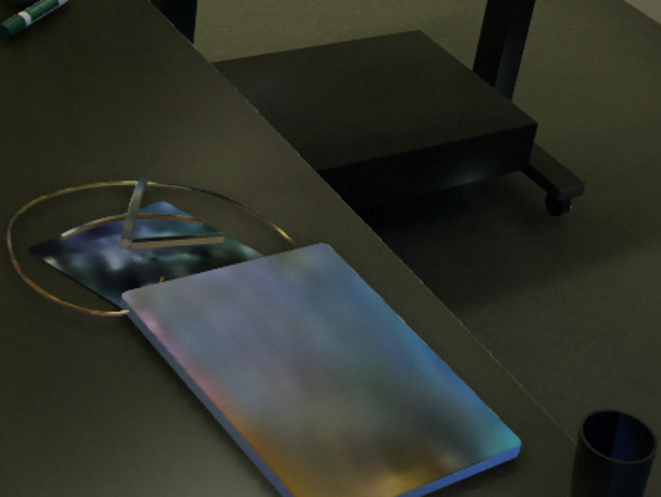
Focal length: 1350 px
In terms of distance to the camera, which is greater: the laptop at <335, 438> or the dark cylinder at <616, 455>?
The laptop.

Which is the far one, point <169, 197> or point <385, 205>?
Point <385, 205>.

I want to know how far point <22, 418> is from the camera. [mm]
1067 mm.

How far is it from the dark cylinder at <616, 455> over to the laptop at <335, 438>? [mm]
256 mm.

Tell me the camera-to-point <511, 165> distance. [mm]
2697 mm.

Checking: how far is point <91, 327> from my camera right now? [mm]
1168 mm.

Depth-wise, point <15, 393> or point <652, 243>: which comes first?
Point <15, 393>.

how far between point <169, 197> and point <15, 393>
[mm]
318 mm.

